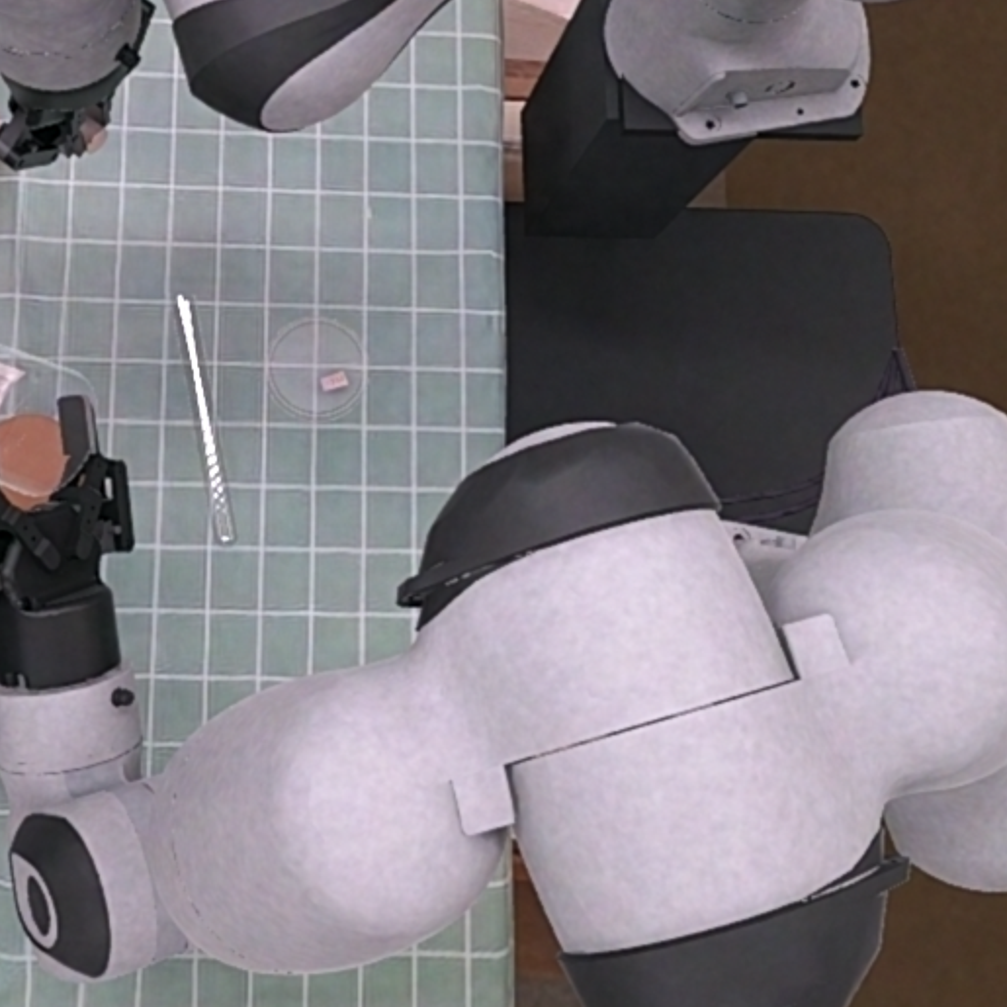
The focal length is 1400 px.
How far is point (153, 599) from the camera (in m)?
1.041
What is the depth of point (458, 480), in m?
1.081
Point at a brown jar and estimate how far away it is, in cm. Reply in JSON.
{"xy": [57, 415], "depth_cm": 82.6}
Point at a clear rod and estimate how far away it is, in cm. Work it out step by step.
Pixel: (227, 528)
Edge pixels: (182, 295), (228, 549)
Size in pixels = sqrt((228 - 182)**2 + (549 - 295)**2) = 258 px
Physical size ~ 19.7 cm
Depth = focal length * physical size / size in pixels = 1400 * 19.7 / 258 = 106.9 cm
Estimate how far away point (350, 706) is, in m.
0.482
